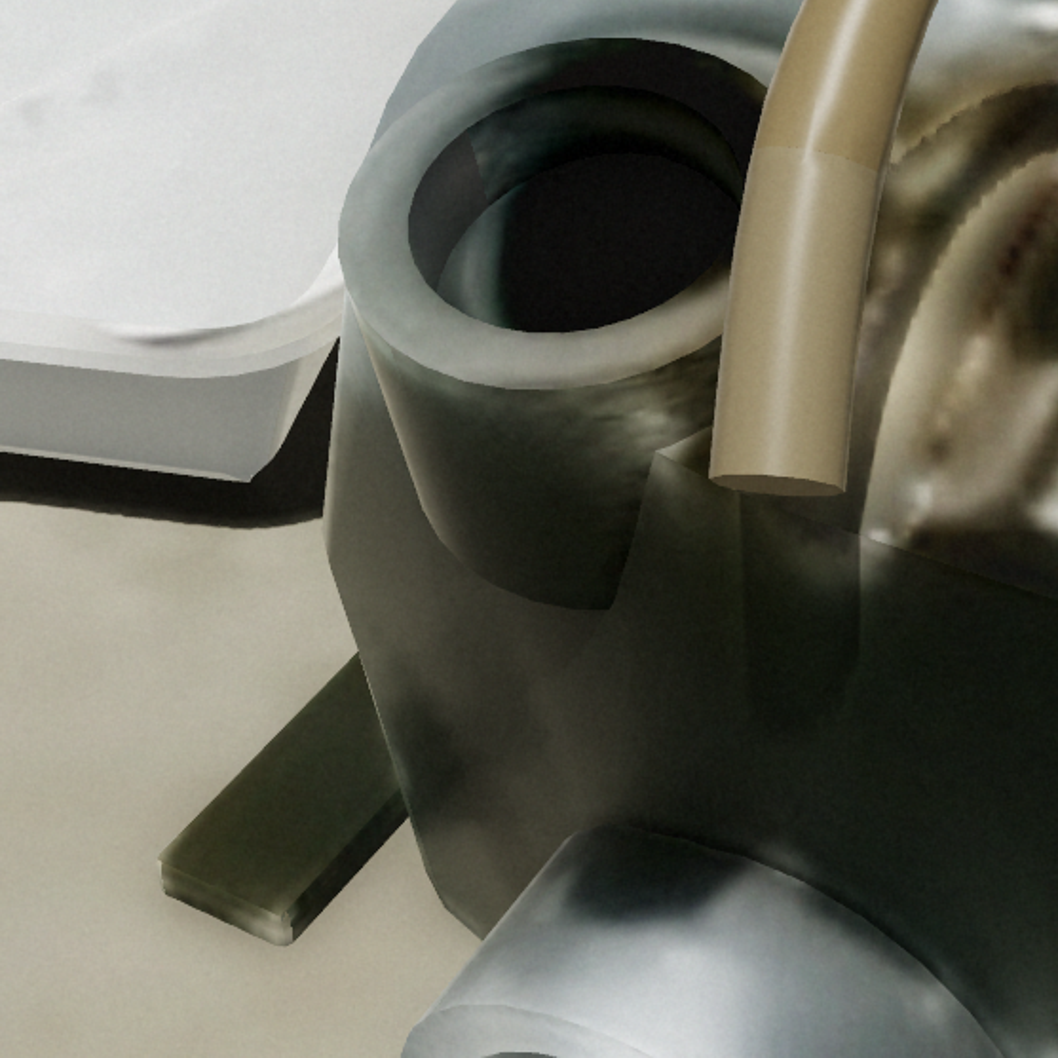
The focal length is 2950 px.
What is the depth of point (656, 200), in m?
0.344
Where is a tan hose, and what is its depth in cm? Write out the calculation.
Pixel: (781, 369)
Edge pixels: (740, 205), (875, 233)
Apparent size = √((875 − 740)² + (233 − 205)²) = 138 px
True size ≈ 1.4 cm
Distance = focal length × true size / apparent size = 2950 × 1.4 / 138 = 29.9 cm
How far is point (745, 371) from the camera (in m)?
0.296
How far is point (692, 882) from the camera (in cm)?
34.9
